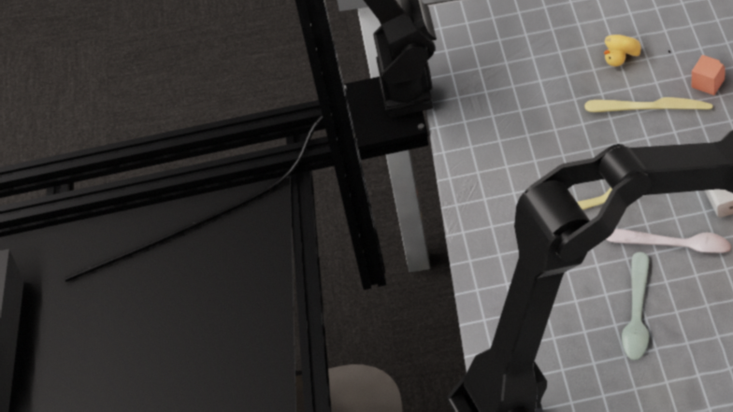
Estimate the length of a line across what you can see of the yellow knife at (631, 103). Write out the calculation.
Actual span ≈ 16.5 cm
Edge pixels: (584, 105), (704, 102)
Span in the image = sqrt((704 - 584)^2 + (105 - 102)^2) = 120 px
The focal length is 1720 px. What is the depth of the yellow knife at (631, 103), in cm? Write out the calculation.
Distance from the camera = focal length * actual span / span in the image = 1720 * 16.5 / 120 = 236.5 cm
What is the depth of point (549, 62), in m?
2.446
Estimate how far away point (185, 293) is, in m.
2.246
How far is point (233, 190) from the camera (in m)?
2.367
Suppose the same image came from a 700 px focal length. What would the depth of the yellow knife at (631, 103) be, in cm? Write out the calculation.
Distance from the camera = focal length * actual span / span in the image = 700 * 16.5 / 120 = 96.2 cm
